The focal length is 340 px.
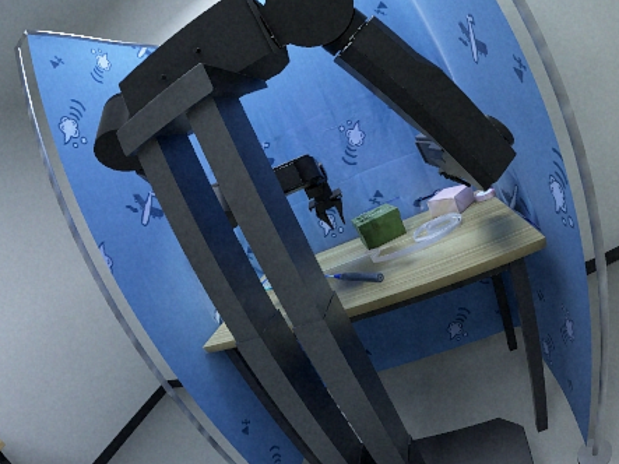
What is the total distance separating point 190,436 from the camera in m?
1.714

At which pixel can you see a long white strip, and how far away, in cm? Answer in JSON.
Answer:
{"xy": [435, 232], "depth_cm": 97.8}

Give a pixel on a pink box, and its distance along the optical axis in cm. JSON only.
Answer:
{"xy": [442, 204], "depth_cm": 106.8}

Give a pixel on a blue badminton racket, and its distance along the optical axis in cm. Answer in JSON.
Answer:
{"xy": [344, 277], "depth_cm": 95.8}

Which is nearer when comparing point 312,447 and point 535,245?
point 312,447

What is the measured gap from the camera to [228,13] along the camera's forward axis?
38.8 cm

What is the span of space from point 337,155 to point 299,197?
0.777 feet

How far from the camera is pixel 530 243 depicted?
2.071 feet

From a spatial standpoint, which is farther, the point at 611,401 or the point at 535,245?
the point at 611,401

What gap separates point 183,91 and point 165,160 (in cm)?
8.9

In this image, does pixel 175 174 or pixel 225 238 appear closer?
pixel 175 174

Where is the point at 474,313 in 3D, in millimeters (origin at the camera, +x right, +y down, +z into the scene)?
(730, 365, 1335)

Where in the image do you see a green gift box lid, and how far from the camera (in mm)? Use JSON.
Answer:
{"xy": [372, 220], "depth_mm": 1103}

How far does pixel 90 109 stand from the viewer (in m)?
0.871

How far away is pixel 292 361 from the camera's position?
466mm

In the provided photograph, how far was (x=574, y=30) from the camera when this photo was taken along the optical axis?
1026 mm

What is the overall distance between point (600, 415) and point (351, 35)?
1035 millimetres

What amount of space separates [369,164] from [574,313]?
895 mm

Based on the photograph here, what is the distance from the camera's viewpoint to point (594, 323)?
1.058 metres

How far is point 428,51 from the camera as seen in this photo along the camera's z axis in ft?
3.496

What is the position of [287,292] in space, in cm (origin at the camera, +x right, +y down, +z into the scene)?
(-2.7, 7.2, 39.2)
